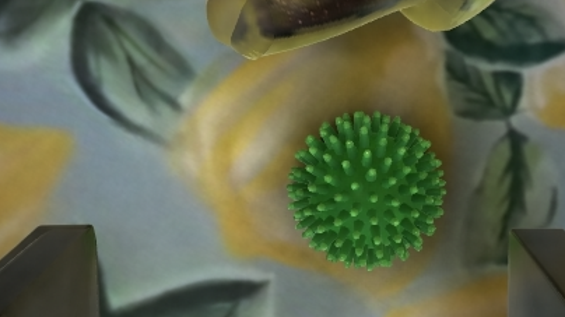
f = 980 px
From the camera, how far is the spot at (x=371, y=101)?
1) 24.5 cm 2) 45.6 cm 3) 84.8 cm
1)
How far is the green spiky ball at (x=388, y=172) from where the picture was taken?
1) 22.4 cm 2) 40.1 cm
1)
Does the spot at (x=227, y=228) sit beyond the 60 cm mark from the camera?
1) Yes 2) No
2)
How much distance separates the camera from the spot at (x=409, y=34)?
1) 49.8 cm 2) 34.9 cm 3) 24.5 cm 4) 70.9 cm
3)
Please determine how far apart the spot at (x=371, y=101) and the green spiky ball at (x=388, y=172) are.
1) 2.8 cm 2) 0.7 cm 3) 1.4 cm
1)
